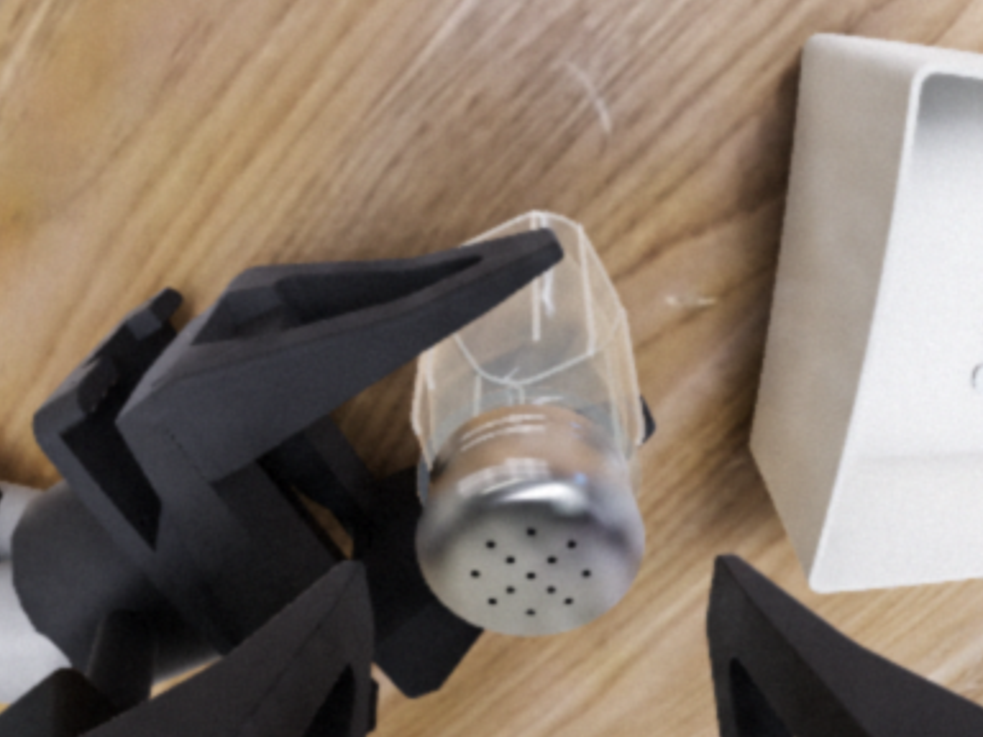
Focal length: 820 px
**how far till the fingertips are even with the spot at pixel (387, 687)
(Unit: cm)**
10.7

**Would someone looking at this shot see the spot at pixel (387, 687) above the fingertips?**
no

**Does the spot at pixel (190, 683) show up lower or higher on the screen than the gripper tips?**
lower

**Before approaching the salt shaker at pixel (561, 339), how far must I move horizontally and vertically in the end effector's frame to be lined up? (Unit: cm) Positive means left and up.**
(-0.4, 2.1)

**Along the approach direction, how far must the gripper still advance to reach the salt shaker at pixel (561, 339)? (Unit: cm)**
4.1

